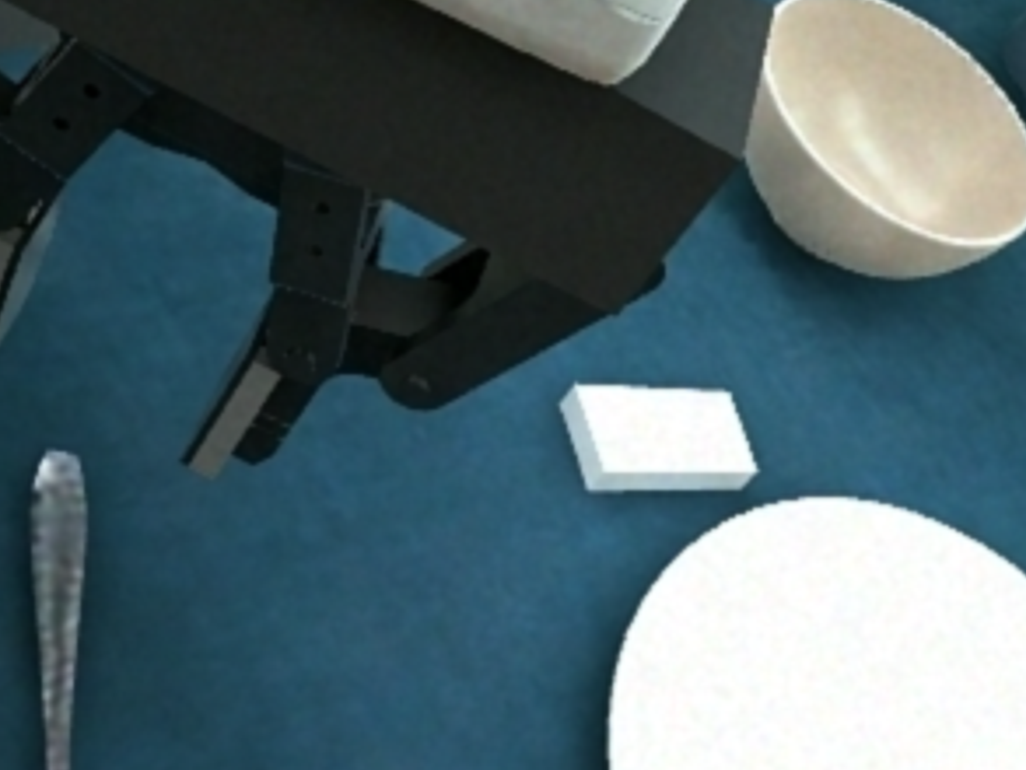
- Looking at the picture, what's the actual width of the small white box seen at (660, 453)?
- About 3.3 centimeters.
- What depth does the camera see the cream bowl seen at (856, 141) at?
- About 69.4 centimeters.
